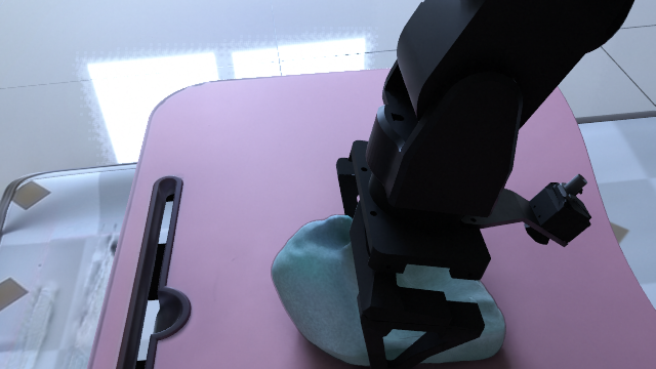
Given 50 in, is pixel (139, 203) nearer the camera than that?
Yes
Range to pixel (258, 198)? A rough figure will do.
Approximately 21 in
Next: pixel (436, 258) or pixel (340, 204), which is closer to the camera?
Pixel (436, 258)
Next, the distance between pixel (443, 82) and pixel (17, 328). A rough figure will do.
Approximately 26 in
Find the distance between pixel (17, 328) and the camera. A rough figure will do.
Approximately 31 in
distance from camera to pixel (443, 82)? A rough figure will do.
Approximately 12 in
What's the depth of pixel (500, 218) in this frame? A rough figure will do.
Approximately 15 in
